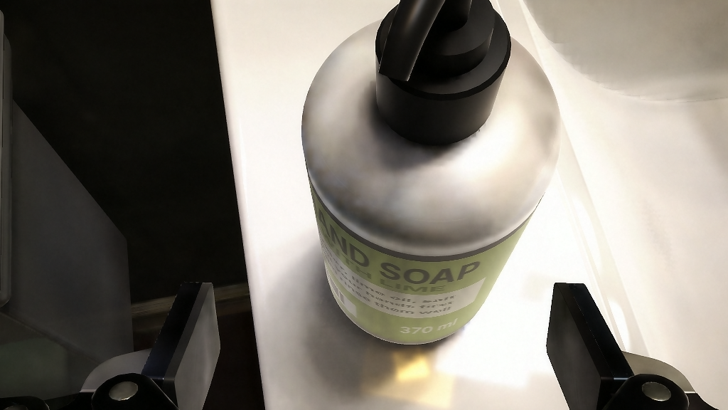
Question: the spot at pixel (387, 306) less than 6 cm from the end effector fingertips
Reply YES or NO.
Answer: YES

Question: is the gripper right of the spot at pixel (201, 55)
Reply YES or NO.
Answer: YES

Question: How far does the hand need to go straight ahead to be even with the spot at pixel (425, 301)?
Answer: I'd say 1.6 cm.

Question: Along the gripper's forward direction, how far do the fingertips have left to the spot at pixel (201, 55)?
Answer: 41.8 cm ahead.

Question: In gripper terms, how much left/right and up/down until the tool tip points at the spot at pixel (425, 301)?
Answer: Shift 1.4 cm right and 1.5 cm down.

